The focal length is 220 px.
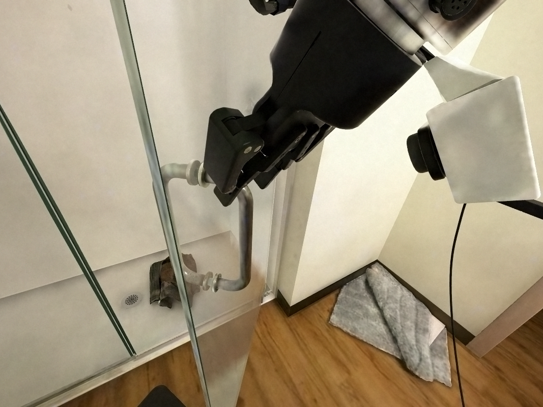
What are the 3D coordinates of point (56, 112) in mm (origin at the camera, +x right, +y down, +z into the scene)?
(-989, -418, 995)

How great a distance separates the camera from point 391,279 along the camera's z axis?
1.512 meters

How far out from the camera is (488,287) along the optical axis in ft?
3.611

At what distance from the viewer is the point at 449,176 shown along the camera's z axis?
7.8 cm

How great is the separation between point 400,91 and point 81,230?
178.2 cm

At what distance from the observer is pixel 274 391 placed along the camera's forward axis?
99.8 centimetres

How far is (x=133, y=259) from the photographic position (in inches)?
61.09

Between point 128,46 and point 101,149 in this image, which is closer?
point 128,46

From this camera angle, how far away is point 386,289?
143.4 centimetres

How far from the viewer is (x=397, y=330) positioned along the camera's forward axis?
4.002ft

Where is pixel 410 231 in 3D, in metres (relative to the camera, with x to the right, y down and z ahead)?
(0.863, 0.174, 1.370)

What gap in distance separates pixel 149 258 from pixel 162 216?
1.613 m

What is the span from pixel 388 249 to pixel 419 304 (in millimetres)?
367

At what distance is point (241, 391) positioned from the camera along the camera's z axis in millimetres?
990

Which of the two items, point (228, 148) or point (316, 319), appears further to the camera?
point (316, 319)

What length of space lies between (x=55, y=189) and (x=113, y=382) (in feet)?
3.238

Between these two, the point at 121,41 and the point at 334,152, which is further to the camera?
the point at 334,152

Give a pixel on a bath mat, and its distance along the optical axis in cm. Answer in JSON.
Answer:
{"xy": [414, 329], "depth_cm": 125.0}
